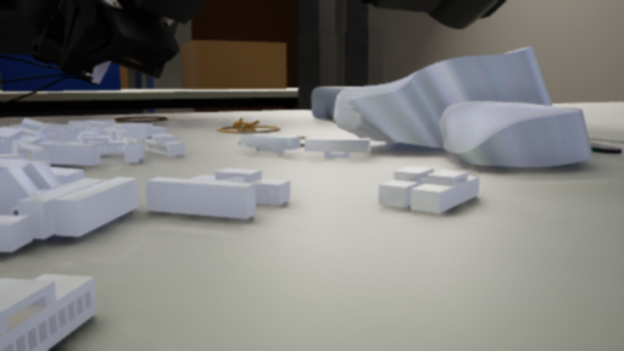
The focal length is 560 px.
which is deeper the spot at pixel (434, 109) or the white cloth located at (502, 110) The spot at pixel (434, 109)
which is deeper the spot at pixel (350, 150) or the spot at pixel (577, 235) The spot at pixel (350, 150)
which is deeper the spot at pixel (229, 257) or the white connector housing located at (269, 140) The white connector housing located at (269, 140)
